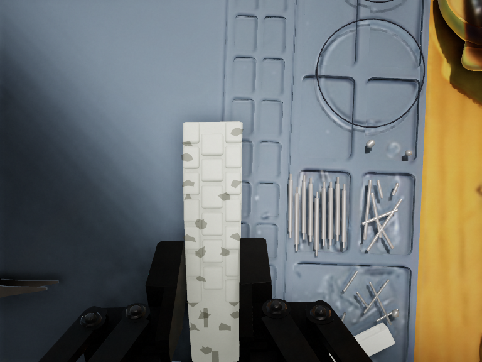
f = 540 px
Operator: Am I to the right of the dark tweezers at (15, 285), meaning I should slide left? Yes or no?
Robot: Yes
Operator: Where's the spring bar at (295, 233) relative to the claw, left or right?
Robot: Right
